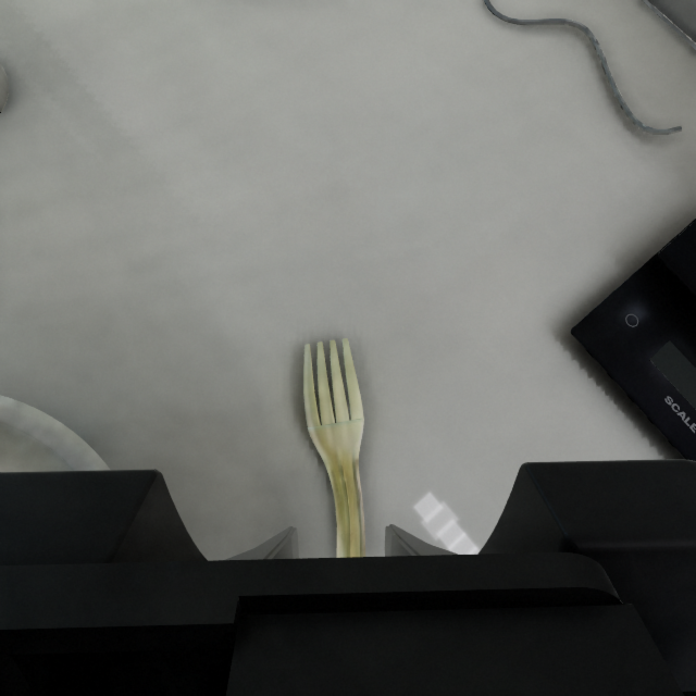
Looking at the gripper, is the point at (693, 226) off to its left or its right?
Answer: right
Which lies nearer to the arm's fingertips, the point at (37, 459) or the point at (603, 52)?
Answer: the point at (37, 459)
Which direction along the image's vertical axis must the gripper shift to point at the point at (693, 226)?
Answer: up
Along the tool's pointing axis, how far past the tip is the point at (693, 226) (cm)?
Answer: 10.8cm
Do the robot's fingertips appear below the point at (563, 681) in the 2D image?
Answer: no
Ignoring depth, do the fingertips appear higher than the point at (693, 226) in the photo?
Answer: no
